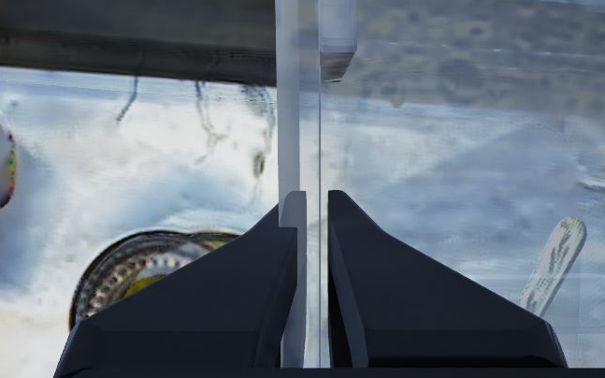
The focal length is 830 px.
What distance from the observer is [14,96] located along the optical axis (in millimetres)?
430

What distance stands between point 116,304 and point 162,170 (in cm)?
34.7

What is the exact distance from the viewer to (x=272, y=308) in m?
0.093

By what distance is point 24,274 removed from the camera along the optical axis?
16.79 inches

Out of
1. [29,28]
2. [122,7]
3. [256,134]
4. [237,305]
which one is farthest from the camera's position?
[256,134]

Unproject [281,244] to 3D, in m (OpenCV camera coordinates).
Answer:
(-0.003, 0.008, 0.114)

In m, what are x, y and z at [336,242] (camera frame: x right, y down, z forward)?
(0.005, 0.008, 0.120)

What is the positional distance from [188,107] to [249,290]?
348mm

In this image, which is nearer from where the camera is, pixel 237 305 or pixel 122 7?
pixel 237 305

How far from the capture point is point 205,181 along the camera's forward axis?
43.3 centimetres

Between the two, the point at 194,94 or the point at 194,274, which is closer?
the point at 194,274

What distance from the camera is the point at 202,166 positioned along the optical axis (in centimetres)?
43.3

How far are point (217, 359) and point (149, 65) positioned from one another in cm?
36.7

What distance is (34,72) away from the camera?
43.0 cm

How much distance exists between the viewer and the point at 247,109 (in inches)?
17.12

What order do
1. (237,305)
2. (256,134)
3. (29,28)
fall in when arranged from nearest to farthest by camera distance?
(237,305), (29,28), (256,134)

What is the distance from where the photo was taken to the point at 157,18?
0.377 meters

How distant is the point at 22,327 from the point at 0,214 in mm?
59

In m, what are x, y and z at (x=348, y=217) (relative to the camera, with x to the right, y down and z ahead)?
(0.007, 0.004, 0.130)

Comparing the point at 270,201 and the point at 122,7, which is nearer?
the point at 122,7

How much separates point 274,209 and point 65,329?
0.319 meters

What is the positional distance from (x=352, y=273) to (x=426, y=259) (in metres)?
0.012

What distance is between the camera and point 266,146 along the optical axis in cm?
43.5
